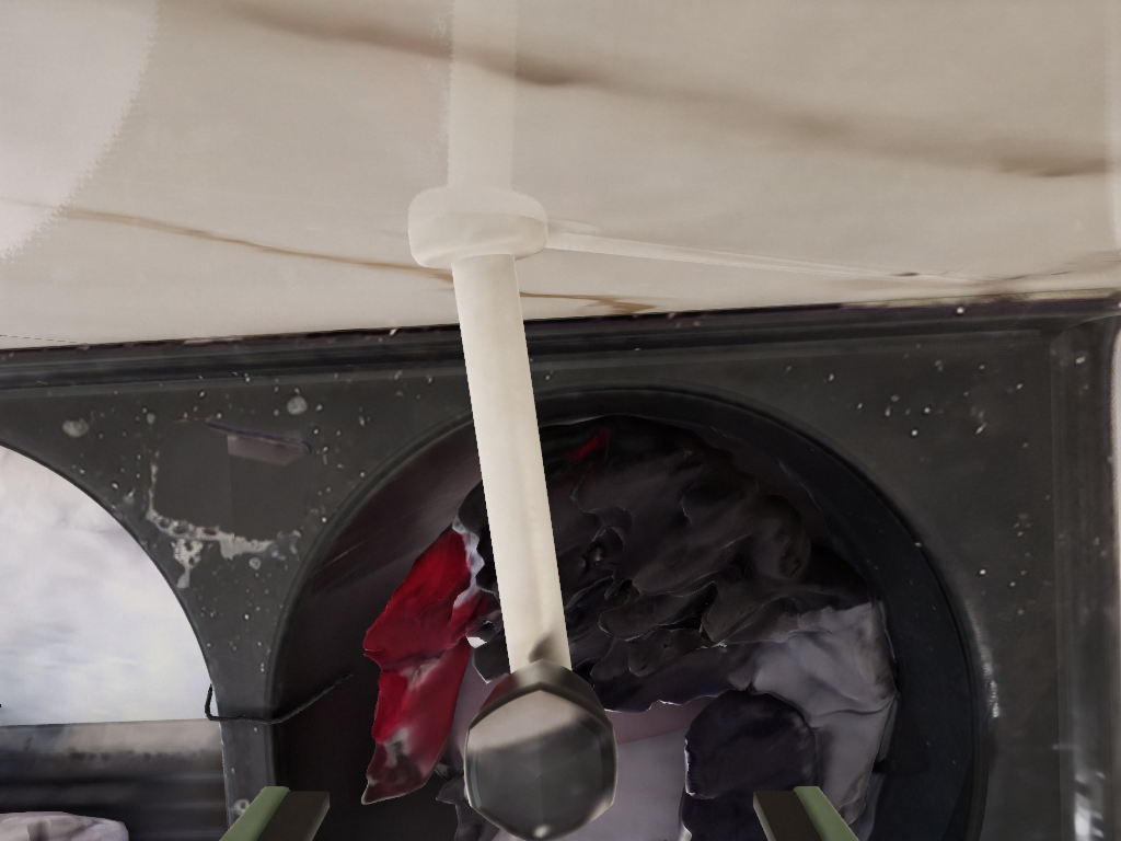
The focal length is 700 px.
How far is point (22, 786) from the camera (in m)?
0.55
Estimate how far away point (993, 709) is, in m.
0.44
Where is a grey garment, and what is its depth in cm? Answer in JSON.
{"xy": [833, 675], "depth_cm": 50.0}
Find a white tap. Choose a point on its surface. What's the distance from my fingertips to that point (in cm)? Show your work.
Where the fingertips would meet: pixel (543, 797), depth ≈ 14.1 cm
White tap: pixel (478, 239), depth ≈ 16.4 cm
Ahead = object depth − fingertip depth = 16.4 − 14.1 = 2.3 cm
Right of the fingertips ≈ -1.6 cm
Down from the fingertips ≈ -11.9 cm
Total distance = √(ahead² + right² + down²) = √(2.3² + (-1.6)² + (-11.9)²) = 12.2 cm
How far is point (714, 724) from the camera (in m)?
0.47
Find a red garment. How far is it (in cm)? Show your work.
Location: (427, 680)
Edge pixels: (383, 800), (442, 531)
Size in the image = √((442 − 383)² + (800 − 531)²) = 275 px
Physical size ≈ 20.5 cm
Distance = focal length × physical size / size in the image = 700 × 20.5 / 275 = 52.2 cm
